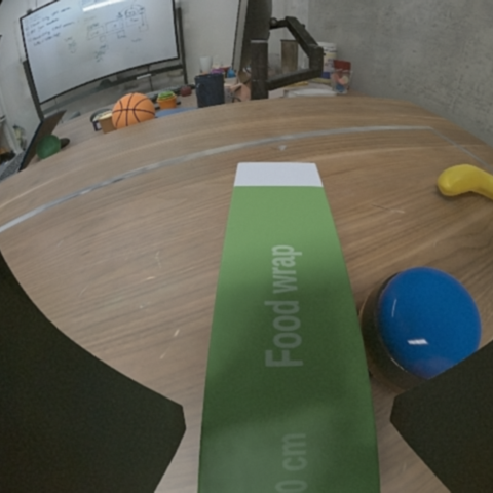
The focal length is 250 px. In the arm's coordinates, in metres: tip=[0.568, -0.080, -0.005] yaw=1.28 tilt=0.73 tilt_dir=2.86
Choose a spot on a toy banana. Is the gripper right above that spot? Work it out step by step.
Toy banana: at (447, 181)
Spot straight below the gripper: (283, 426)
Gap right in the picture ≈ 0.208 m
Gap up in the picture ≈ 0.213 m
Picture right, in the arm's axes = (cos(yaw), sin(yaw)) = (cos(1.28), sin(1.28)) = (0.287, 0.958)
Picture up, in the arm's axes = (-sin(yaw), cos(yaw)) = (-0.958, 0.287)
Move = gap right × picture right + gap up × picture up = 0.208 × (0.287, 0.958) + 0.213 × (-0.958, 0.287) = (-0.144, 0.260) m
Target = tip + move = (0.568, -0.080) + (-0.144, 0.260) = (0.424, 0.180) m
Length of the move = √((-0.144)² + 0.260²) = 0.297 m
Lined up (within 0.02 m)? 0.297 ≥ 0.02, so no
